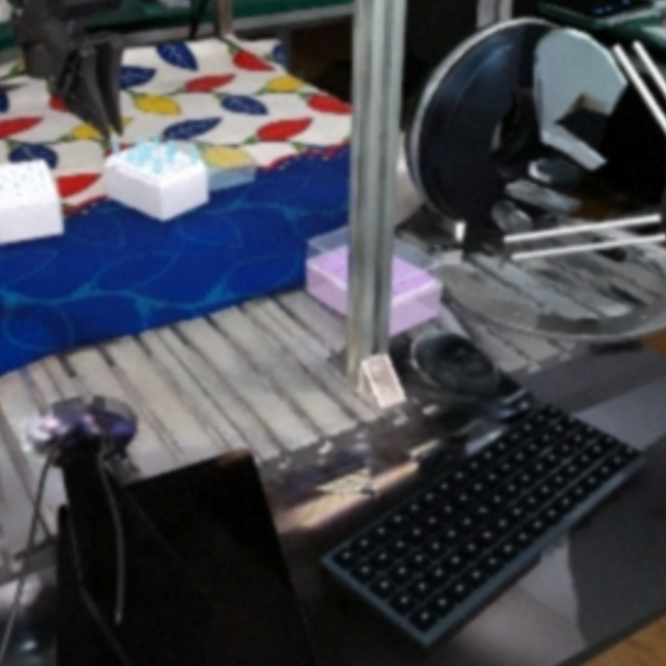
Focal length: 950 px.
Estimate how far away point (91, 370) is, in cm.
93.7
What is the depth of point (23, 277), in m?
1.107
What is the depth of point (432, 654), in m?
0.649
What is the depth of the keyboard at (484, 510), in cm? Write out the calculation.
Real size ~ 9.9 cm
Endpoints: (450, 470), (533, 567)
Apparent size = sqrt((533 - 450)**2 + (567 - 470)**2) = 128 px
Depth = focal length * real size / apparent size = 950 * 9.9 / 128 = 73.5 cm
